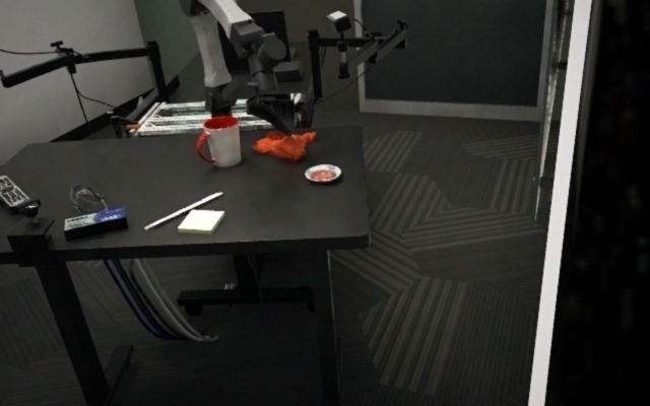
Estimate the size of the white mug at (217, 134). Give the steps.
Physical size ≈ 13.2 cm
Edge pixels: (216, 116), (219, 166)
Size in the image = √((219 − 216)² + (166 − 116)²) = 50 px
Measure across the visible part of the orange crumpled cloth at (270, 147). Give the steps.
Physical size ≈ 14.8 cm
Edge pixels: (251, 147), (305, 147)
Size in the image = 305 − 251 = 54 px
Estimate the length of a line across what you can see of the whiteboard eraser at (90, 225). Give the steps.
Physical size ≈ 12.9 cm
Edge pixels: (64, 231), (126, 217)
Size in the image = √((126 − 64)² + (231 − 217)²) = 64 px
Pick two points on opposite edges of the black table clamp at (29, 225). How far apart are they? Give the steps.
Physical size ≈ 14.4 cm
Edge pixels: (28, 199), (33, 266)
Size in the image = √((33 − 28)² + (266 − 199)²) = 67 px
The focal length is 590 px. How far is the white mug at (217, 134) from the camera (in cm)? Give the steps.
Distance = focal length × physical size ÷ size in the image = 590 × 13.2 ÷ 50 = 155.8 cm
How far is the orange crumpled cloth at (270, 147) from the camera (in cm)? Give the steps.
Distance = focal length × physical size ÷ size in the image = 590 × 14.8 ÷ 54 = 161.7 cm
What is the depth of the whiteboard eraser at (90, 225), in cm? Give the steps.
Distance = focal length × physical size ÷ size in the image = 590 × 12.9 ÷ 64 = 118.9 cm
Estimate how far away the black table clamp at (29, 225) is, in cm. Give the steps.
Distance = focal length × physical size ÷ size in the image = 590 × 14.4 ÷ 67 = 126.8 cm
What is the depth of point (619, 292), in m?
0.816
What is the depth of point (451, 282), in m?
2.374
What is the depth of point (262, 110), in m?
1.446
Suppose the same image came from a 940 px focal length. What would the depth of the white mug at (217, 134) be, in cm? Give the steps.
Distance = focal length × physical size ÷ size in the image = 940 × 13.2 ÷ 50 = 248.2 cm
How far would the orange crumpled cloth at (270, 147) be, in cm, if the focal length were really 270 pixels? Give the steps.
Distance = focal length × physical size ÷ size in the image = 270 × 14.8 ÷ 54 = 74.0 cm
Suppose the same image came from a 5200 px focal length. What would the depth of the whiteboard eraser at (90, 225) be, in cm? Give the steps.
Distance = focal length × physical size ÷ size in the image = 5200 × 12.9 ÷ 64 = 1048.1 cm
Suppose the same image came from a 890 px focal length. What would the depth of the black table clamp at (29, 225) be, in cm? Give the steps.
Distance = focal length × physical size ÷ size in the image = 890 × 14.4 ÷ 67 = 191.3 cm
